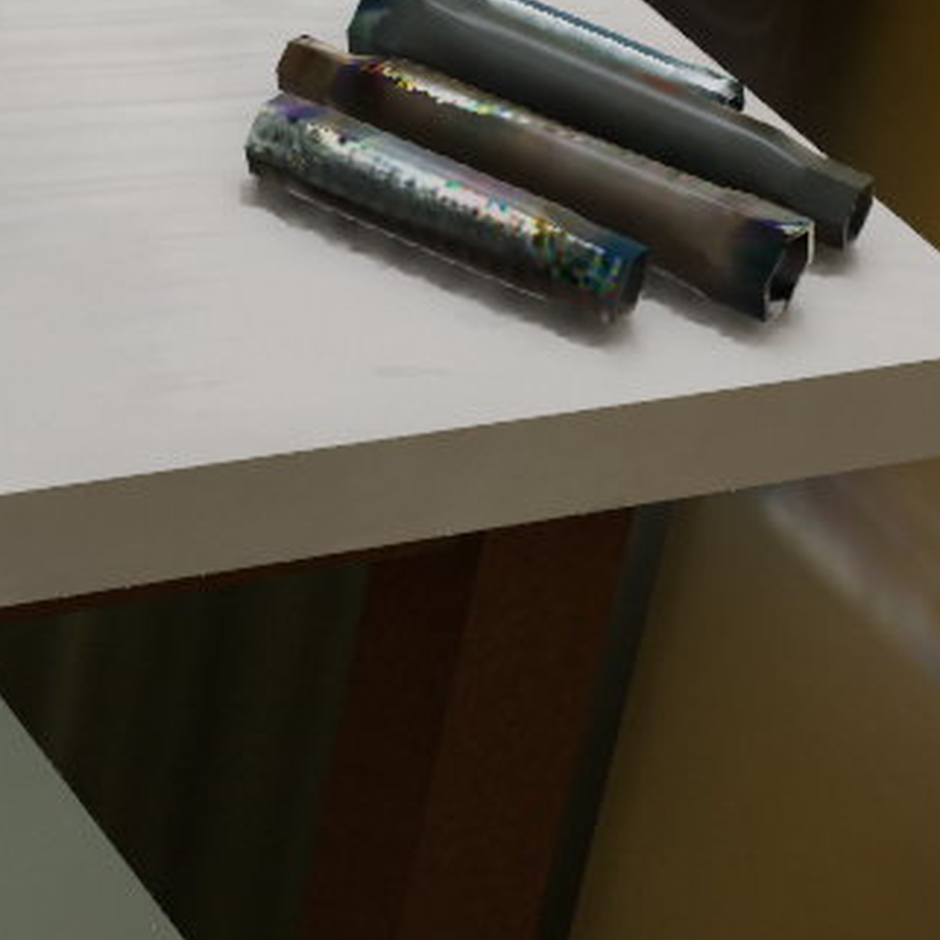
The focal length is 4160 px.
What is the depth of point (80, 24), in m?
0.916
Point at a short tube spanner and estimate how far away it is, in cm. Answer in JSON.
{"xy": [446, 188], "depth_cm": 84.1}
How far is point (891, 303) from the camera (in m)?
0.871
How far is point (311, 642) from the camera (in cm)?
169.2
